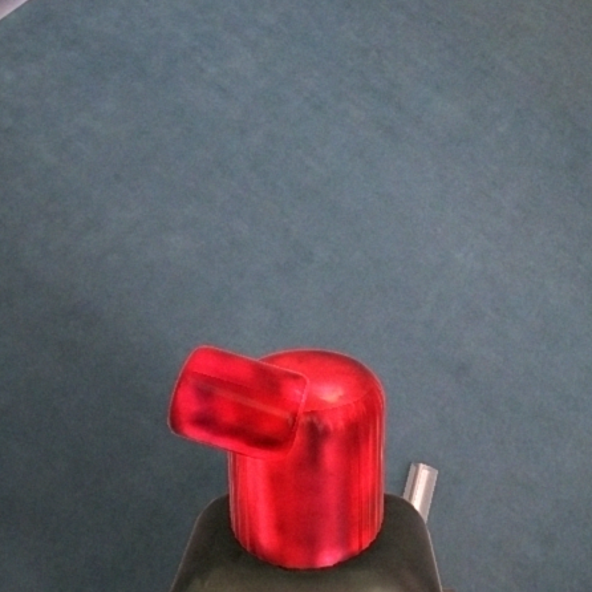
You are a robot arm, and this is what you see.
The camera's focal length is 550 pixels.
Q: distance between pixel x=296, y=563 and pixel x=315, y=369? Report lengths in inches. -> 1.2
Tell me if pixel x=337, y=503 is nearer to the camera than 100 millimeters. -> Yes.
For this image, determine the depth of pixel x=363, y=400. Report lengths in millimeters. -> 85
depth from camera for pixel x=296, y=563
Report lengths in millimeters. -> 87
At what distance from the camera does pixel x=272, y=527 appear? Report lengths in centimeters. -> 8.6
